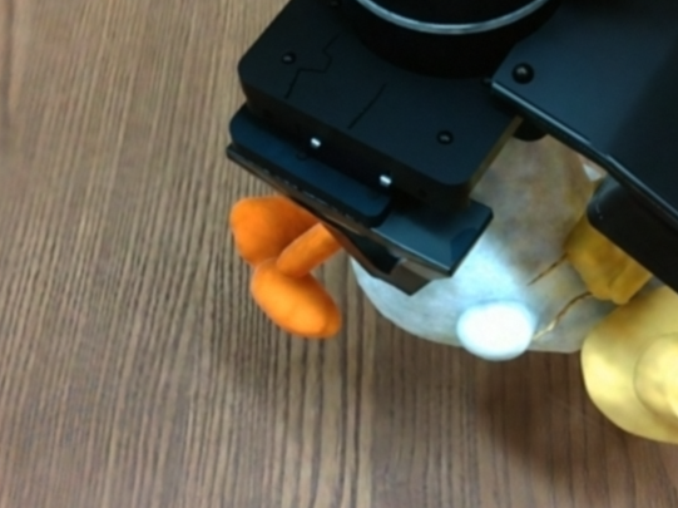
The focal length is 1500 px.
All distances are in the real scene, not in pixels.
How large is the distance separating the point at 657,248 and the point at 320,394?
25.0cm

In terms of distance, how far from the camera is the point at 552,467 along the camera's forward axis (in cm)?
55.9

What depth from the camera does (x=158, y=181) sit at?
0.640 metres

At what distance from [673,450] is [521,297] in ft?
0.526

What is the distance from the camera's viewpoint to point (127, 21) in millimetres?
694

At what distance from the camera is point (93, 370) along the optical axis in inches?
23.10

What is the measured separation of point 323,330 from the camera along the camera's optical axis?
1.509ft

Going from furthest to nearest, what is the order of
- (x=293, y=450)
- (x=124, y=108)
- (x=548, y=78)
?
(x=124, y=108)
(x=293, y=450)
(x=548, y=78)

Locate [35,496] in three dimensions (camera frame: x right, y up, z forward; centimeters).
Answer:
(-11.2, -8.9, 55.6)

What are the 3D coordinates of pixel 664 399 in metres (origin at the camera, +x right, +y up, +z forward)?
(0.092, -0.041, 0.424)

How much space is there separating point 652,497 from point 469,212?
225mm

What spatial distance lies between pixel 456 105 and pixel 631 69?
4.1cm

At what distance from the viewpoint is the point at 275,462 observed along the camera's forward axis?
562 mm

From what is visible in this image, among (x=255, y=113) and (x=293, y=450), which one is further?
(x=293, y=450)

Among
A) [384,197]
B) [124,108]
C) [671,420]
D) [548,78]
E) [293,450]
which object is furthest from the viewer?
[124,108]

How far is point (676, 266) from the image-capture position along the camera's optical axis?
1.151ft

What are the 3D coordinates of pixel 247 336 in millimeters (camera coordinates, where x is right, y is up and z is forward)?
(-36, -33, 594)

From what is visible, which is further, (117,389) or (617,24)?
(117,389)

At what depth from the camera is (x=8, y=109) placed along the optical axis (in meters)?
0.664

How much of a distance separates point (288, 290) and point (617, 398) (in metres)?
0.103

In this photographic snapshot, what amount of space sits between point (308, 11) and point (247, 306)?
252 mm

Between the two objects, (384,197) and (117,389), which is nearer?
(384,197)

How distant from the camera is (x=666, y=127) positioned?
33.7 centimetres
